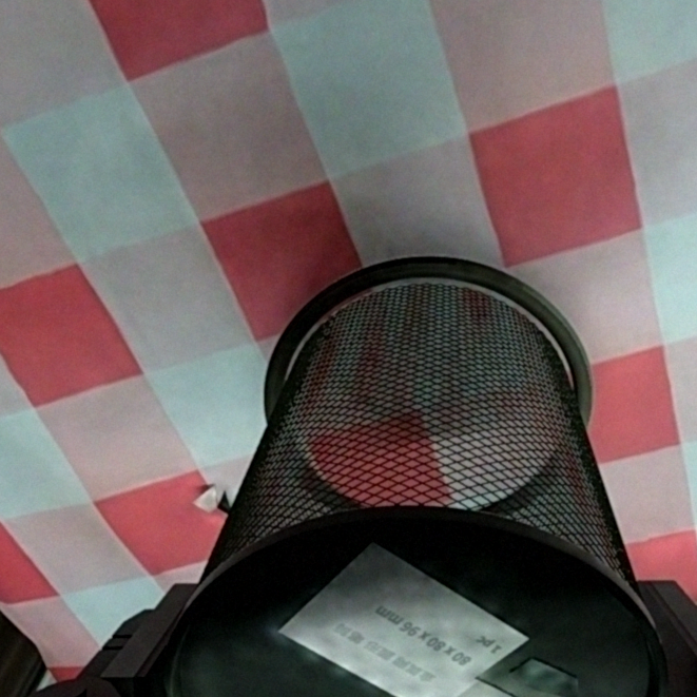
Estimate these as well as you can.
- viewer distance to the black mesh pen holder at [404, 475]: 10.5 cm
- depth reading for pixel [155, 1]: 18.6 cm
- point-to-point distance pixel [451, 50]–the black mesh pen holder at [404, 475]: 12.5 cm
